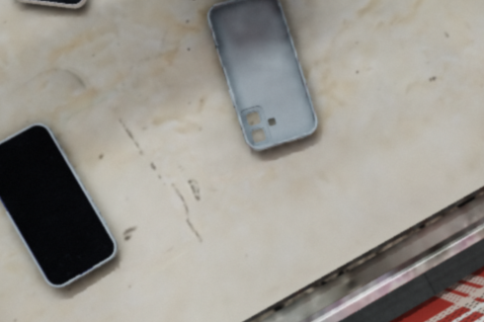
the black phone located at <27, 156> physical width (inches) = 2.7
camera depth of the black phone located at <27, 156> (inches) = 22.1
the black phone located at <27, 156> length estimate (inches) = 5.7
